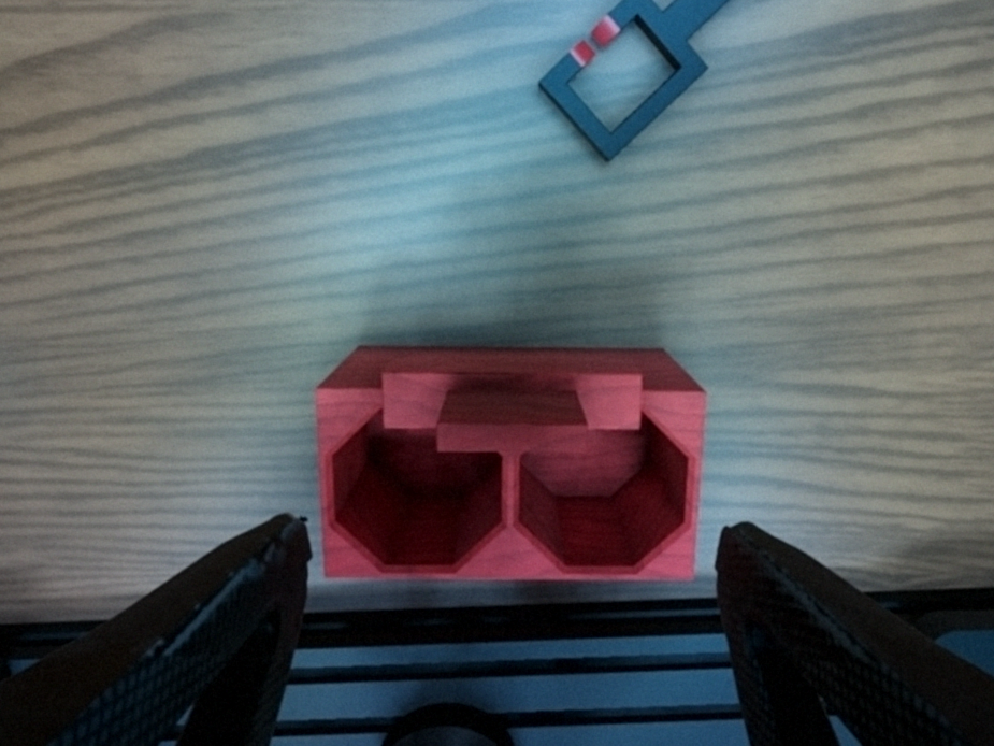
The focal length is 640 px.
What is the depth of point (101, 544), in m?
0.23
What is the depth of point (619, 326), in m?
0.21
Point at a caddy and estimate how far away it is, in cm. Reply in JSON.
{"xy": [509, 419], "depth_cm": 12.9}
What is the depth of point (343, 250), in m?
0.21
